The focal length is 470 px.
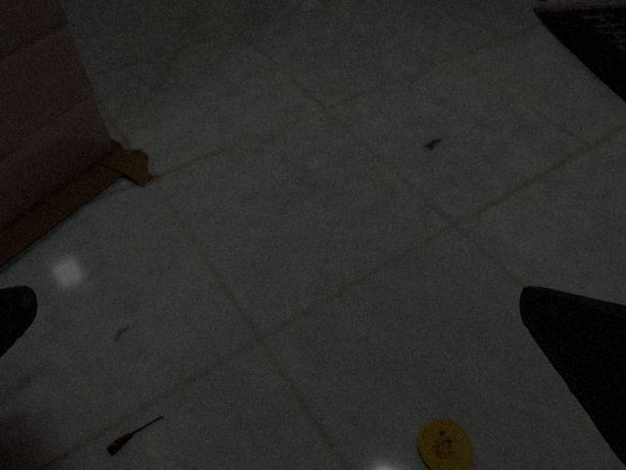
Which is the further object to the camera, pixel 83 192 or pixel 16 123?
pixel 83 192

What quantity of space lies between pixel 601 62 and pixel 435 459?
1078 millimetres

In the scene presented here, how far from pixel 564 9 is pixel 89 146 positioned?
131.1 centimetres

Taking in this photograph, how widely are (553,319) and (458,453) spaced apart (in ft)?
1.853

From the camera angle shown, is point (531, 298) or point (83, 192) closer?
point (531, 298)

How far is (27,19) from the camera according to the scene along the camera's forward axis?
0.667m

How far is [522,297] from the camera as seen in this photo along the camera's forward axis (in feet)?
0.315

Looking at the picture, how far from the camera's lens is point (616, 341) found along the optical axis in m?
0.066

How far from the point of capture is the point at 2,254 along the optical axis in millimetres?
726

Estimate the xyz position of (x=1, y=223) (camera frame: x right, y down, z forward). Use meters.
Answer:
(-0.505, -0.018, 0.757)

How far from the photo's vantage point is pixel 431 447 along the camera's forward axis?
57.5 centimetres

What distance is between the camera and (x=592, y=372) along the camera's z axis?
0.072 m

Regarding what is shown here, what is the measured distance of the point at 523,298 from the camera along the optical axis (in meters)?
0.096

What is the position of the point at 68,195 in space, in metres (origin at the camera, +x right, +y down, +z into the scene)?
(-0.427, -0.069, 0.817)

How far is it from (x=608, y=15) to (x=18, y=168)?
1516mm

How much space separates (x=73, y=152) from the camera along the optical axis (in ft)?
2.704

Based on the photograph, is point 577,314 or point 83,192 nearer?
point 577,314
